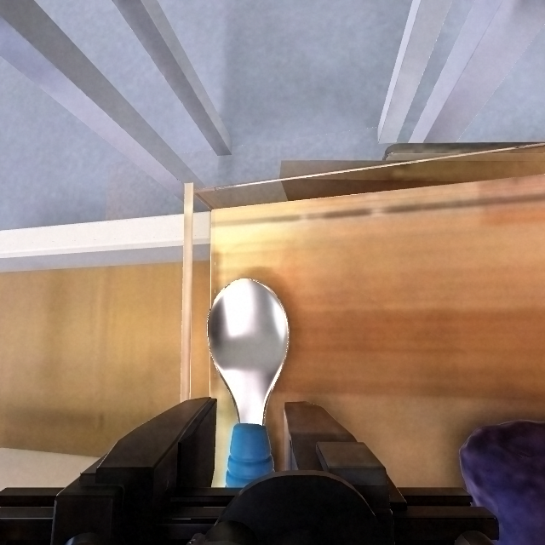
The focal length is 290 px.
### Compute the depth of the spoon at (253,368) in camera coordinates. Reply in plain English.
10.7 cm.

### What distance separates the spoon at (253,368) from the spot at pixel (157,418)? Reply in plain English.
They're about 3.8 cm apart.

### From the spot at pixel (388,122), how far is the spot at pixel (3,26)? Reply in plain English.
It comes to 60.3 cm.

